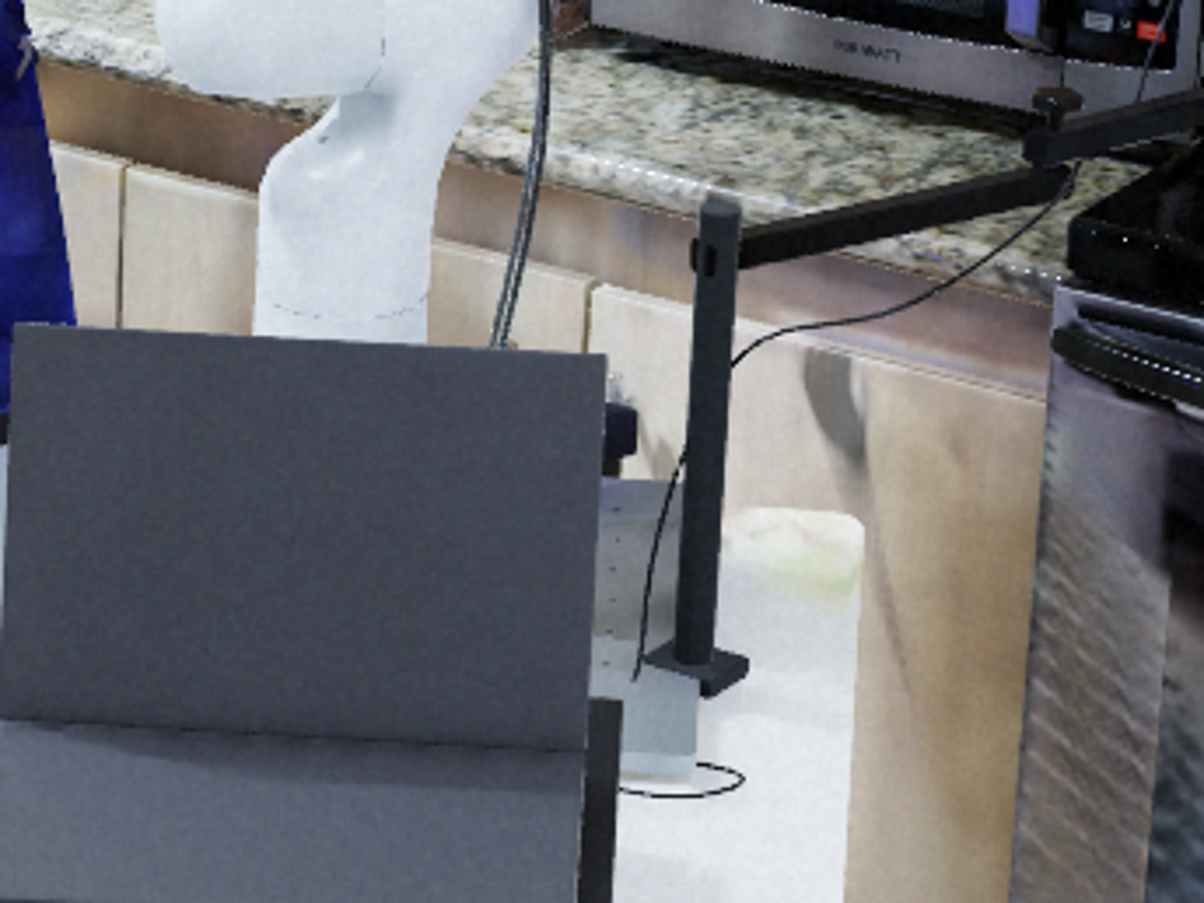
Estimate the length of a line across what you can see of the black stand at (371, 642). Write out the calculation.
Real size: about 33.9 cm
Endpoints: (0, 620), (591, 656)
Apparent size = sqrt((591 - 0)^2 + (656 - 620)^2) = 592 px
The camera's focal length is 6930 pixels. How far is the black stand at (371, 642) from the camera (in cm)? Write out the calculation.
Depth = focal length * real size / apparent size = 6930 * 33.9 / 592 = 396.8 cm
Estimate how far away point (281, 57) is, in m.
4.33
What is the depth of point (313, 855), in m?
3.84
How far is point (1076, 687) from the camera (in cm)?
477.2
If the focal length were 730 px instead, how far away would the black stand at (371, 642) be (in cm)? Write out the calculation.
Depth = focal length * real size / apparent size = 730 * 33.9 / 592 = 41.8 cm
